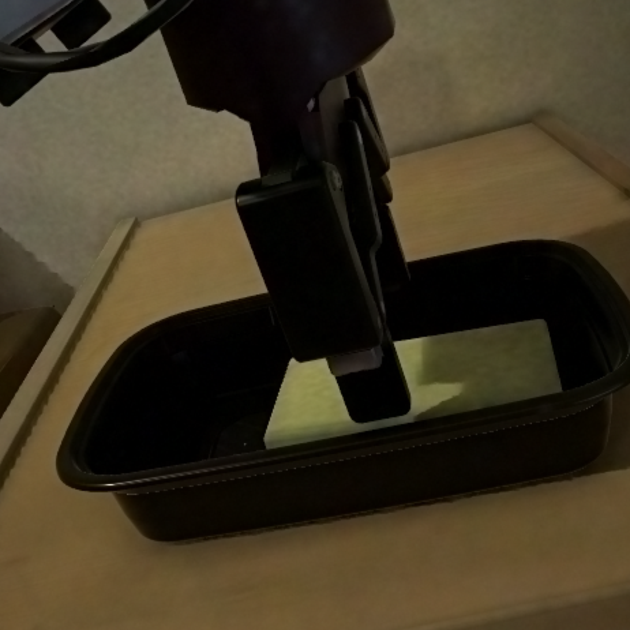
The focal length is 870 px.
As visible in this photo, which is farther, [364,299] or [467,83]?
[467,83]

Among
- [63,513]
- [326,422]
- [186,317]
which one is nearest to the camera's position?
[326,422]

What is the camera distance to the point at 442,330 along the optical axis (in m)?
0.414

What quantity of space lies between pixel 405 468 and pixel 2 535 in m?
0.180

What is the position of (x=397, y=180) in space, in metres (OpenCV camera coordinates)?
(0.066, -0.108, 0.697)

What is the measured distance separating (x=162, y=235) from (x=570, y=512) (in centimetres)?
49.5

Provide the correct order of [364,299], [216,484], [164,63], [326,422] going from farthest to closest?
1. [164,63]
2. [326,422]
3. [216,484]
4. [364,299]

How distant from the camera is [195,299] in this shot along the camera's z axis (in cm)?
56.8

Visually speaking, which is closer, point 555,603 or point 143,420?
point 555,603

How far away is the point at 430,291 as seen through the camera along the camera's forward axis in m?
0.410

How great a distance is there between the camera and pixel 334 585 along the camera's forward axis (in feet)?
0.962

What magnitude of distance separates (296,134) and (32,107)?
574 mm

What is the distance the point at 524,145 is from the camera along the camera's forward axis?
699 mm

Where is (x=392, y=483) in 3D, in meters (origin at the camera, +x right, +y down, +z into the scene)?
(0.027, 0.059, 0.311)

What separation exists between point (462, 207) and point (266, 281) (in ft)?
1.222

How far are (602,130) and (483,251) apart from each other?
42.2 cm

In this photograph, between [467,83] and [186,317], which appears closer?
[186,317]

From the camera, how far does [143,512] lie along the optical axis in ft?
1.062

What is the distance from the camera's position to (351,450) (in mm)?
300

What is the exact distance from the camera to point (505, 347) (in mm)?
359

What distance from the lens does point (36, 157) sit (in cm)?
78.5

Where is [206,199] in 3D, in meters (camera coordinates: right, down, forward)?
(-0.100, -0.106, 0.798)

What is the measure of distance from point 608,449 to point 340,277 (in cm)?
13.8
